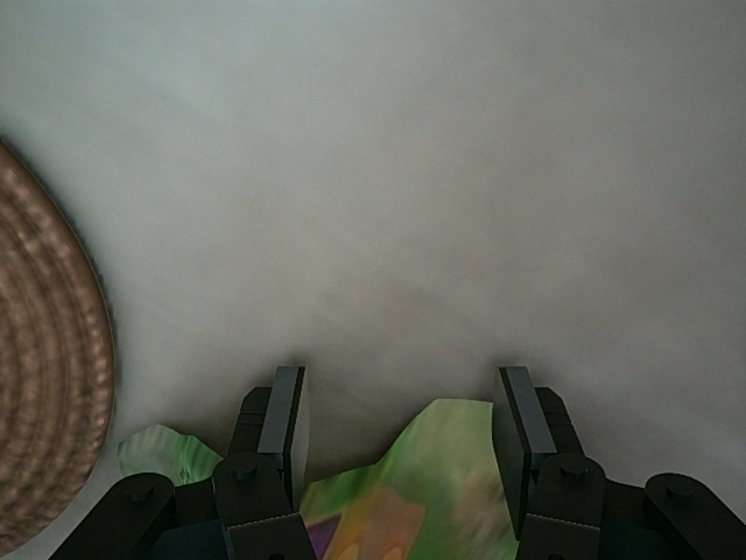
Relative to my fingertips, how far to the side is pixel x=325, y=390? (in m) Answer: 0.019 m left
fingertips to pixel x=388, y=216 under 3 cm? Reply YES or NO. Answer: NO
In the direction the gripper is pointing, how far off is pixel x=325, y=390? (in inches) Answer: About 0.5 in
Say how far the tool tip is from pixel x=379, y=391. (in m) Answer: About 0.015 m
